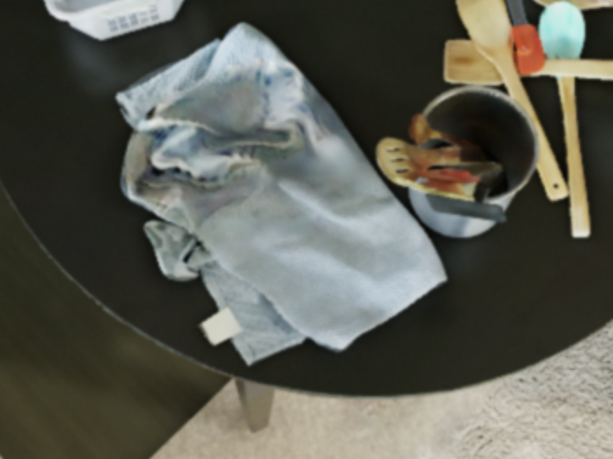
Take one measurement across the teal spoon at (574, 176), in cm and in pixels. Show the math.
Physical size ≈ 21.3 cm
Opposite edges: (565, 77), (581, 237)
Size in pixels = √((581 - 565)² + (237 - 77)²) = 161 px
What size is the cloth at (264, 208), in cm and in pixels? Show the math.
Physical size ≈ 43.8 cm
Opposite edges: (167, 64), (353, 340)
Size in pixels = √((353 - 167)² + (340 - 64)²) = 333 px
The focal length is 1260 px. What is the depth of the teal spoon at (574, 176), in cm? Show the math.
Distance = focal length × physical size / size in pixels = 1260 × 21.3 / 161 = 166.7 cm
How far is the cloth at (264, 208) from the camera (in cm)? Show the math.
Distance = focal length × physical size / size in pixels = 1260 × 43.8 / 333 = 165.7 cm
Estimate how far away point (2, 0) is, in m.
1.669
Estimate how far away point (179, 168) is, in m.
1.581
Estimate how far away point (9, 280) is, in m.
2.339
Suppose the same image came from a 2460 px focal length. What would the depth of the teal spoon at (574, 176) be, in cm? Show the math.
Distance = focal length × physical size / size in pixels = 2460 × 21.3 / 161 = 325.5 cm
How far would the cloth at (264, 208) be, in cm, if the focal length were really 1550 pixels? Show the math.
Distance = focal length × physical size / size in pixels = 1550 × 43.8 / 333 = 203.9 cm
